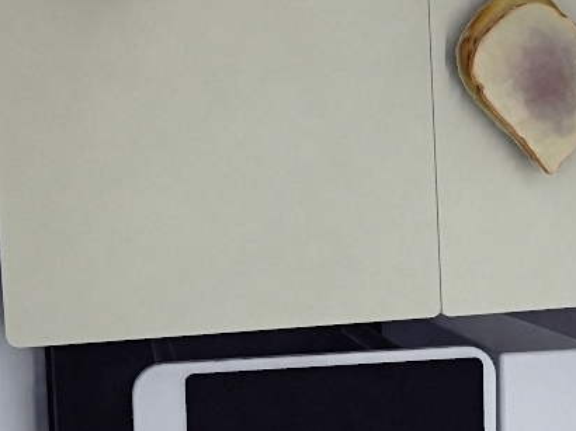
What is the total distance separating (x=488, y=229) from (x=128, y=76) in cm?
36.8

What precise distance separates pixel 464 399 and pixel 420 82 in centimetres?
39.2

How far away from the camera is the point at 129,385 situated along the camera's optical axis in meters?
1.811

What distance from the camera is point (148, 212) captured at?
1.048 m

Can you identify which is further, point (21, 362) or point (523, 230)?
point (21, 362)

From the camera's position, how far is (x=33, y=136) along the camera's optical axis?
3.380 feet

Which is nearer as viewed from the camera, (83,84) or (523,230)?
(83,84)

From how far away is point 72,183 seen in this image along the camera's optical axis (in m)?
1.037

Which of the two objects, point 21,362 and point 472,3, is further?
point 21,362

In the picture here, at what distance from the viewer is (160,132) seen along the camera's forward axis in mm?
1047

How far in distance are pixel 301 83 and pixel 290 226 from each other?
0.133 meters

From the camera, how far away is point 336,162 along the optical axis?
1073 millimetres

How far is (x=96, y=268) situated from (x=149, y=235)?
2.26 inches

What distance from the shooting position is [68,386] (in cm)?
179.7

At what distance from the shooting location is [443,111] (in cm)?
108.7

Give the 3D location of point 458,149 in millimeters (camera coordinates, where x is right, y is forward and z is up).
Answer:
(162, 1090, 63)

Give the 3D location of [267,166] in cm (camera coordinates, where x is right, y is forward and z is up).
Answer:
(-1.9, 106.3, 4.5)

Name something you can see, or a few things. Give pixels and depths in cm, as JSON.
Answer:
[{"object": "mouse mat", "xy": [409, 424], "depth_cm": 126.8}, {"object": "bread slice", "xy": [557, 89], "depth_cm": 106.1}]
